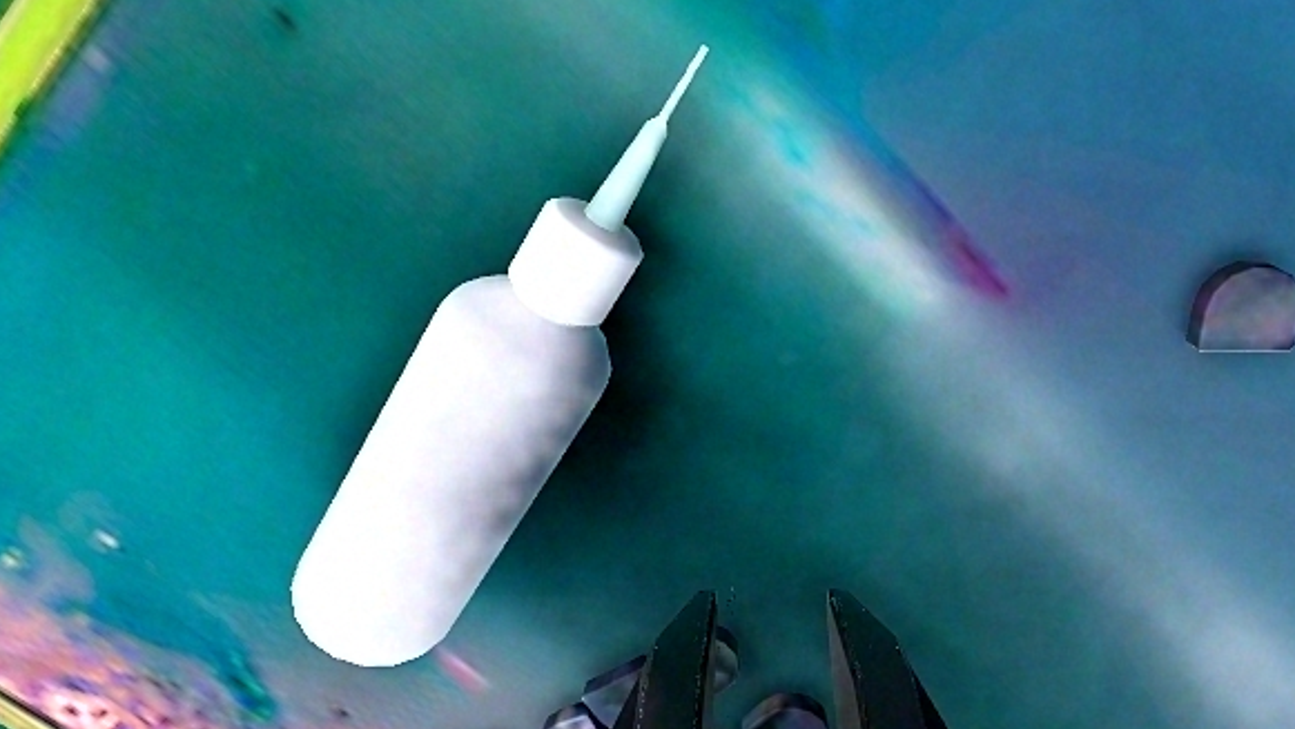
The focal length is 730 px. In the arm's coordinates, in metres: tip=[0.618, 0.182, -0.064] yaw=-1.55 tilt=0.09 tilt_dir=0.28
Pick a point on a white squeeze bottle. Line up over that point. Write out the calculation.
White squeeze bottle: at (536, 335)
Where the gripper would land: (770, 507)
Offset right in the image ≈ -0.039 m
Offset up in the image ≈ 0.052 m
Image right, in the arm's axes = (cos(yaw), sin(yaw)) = (cos(-1.55), sin(-1.55)) = (0.021, -1.000)
Image up, in the arm's axes = (-sin(yaw), cos(yaw)) = (1.000, 0.021)
Move = offset right * image right + offset up * image up = -0.039 * (0.021, -1.000) + 0.052 * (1.000, 0.021) = (0.051, 0.040) m
Goal = tip + move = (0.618, 0.182) + (0.051, 0.040) = (0.669, 0.222) m
Length of the move = sqrt(0.051^2 + 0.040^2) = 0.065 m
Lined up to begin with (within 0.02 m)? 0.065 >= 0.02, so no
